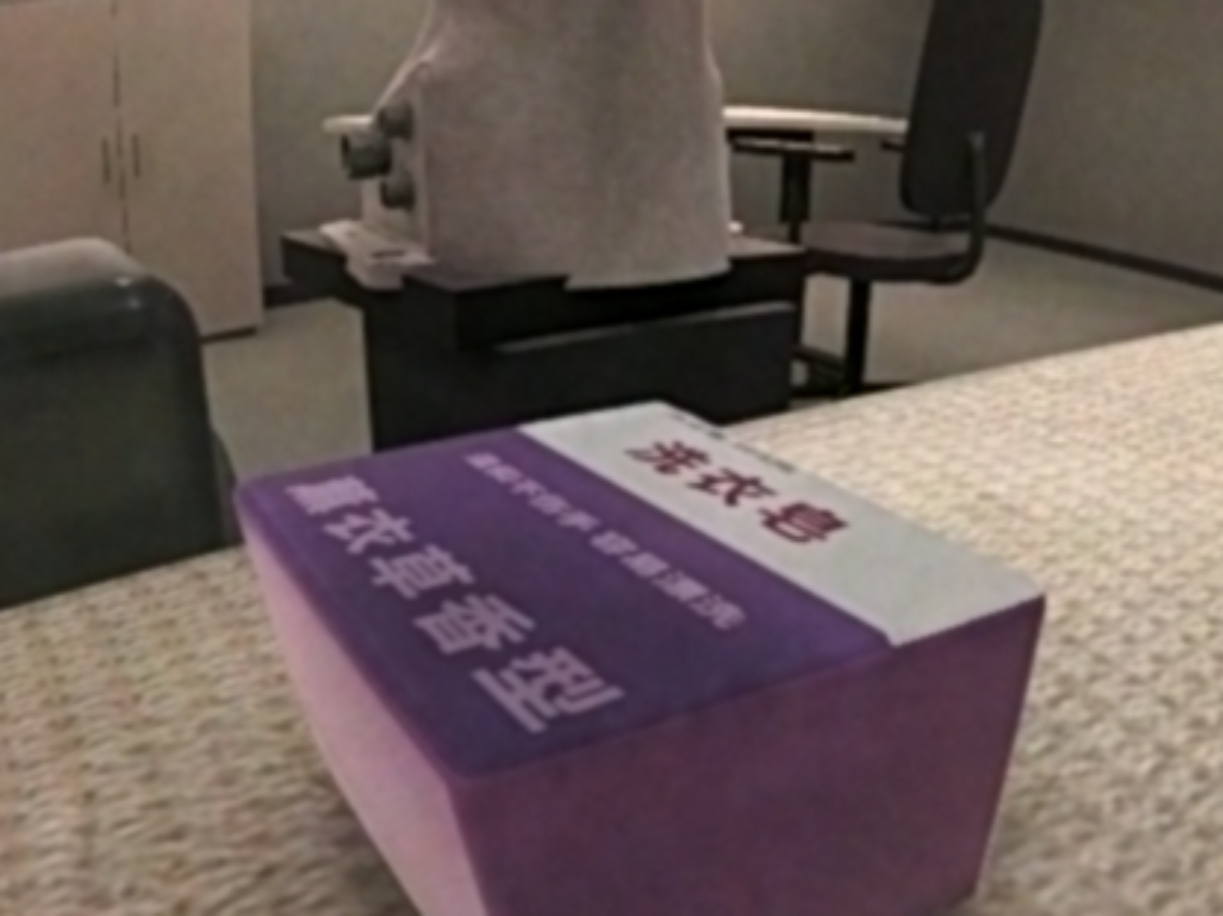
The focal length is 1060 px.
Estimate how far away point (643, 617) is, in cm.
9.3
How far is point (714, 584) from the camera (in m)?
0.099
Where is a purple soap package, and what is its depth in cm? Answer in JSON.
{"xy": [652, 640], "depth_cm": 9.0}
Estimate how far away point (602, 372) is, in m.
0.391
